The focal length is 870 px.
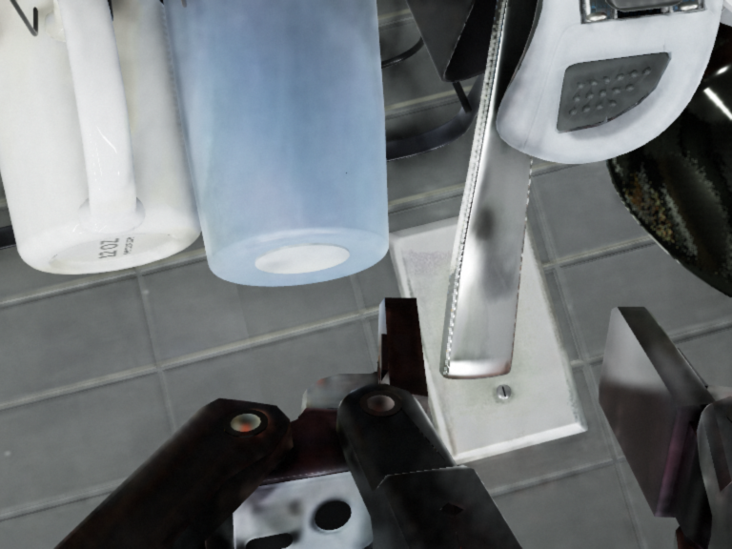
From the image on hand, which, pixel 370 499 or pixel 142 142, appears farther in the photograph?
pixel 142 142

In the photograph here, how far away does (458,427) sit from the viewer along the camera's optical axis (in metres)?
0.40

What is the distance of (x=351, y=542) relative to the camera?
0.12 metres

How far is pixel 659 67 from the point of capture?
156mm

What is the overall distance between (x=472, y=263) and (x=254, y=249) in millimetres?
142

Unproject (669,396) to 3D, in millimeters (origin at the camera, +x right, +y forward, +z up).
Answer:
(47, 134, -19)

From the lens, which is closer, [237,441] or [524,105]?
[237,441]

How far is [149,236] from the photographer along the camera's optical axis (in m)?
0.35

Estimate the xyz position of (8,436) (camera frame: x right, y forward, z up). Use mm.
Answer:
(-166, 403, -75)

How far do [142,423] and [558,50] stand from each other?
0.30 m

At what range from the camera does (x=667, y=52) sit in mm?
155

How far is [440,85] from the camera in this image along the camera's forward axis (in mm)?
435

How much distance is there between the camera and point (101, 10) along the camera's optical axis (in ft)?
0.96

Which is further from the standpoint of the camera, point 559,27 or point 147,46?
point 147,46

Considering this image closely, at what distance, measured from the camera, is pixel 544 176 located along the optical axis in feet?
1.40

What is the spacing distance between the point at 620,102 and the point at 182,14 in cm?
22.7

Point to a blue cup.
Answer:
(248, 102)

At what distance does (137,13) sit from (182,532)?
28.8cm
